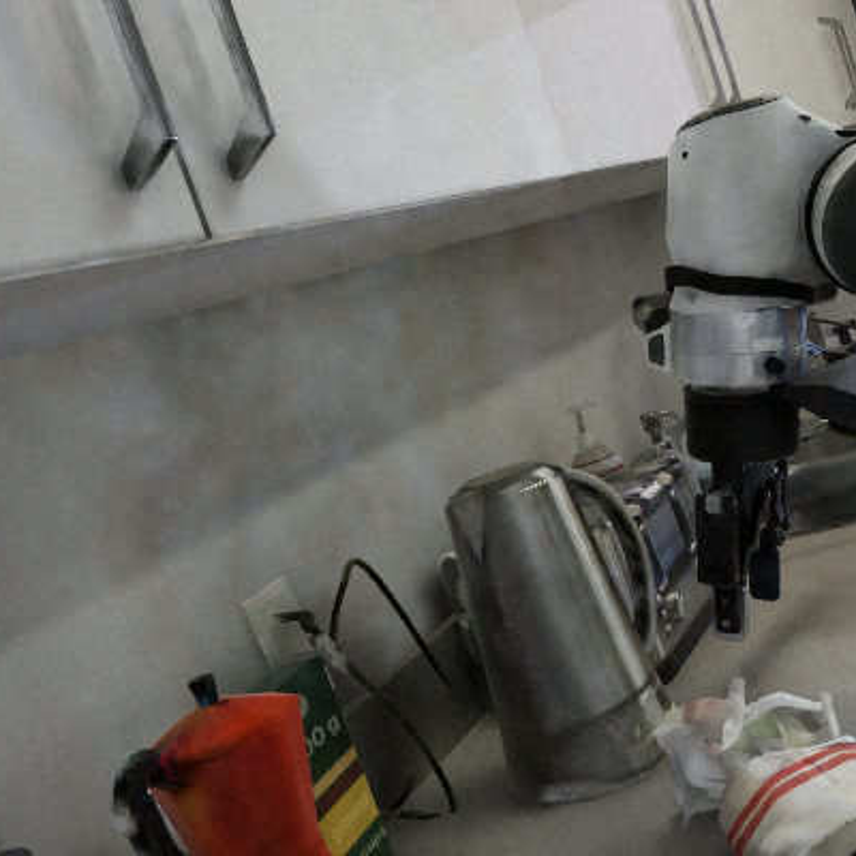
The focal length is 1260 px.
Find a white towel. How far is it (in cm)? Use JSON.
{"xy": [756, 750], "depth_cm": 97.2}
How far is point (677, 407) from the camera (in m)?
2.195
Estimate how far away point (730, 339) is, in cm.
79.5
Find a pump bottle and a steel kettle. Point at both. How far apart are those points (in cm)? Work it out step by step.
Pump bottle: at (600, 461), depth ≈ 163.0 cm
Steel kettle: at (557, 625), depth ≈ 105.4 cm
Gap across the image ≈ 16.0 cm
Depth gap = 163.0 - 105.4 = 57.6 cm
Straight-line distance = sqrt(gap across the image^2 + depth gap^2) = sqrt(16.0^2 + 57.6^2) = 59.8 cm
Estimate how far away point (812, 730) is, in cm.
97.5
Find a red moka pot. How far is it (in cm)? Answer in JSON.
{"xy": [210, 790], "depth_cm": 76.6}
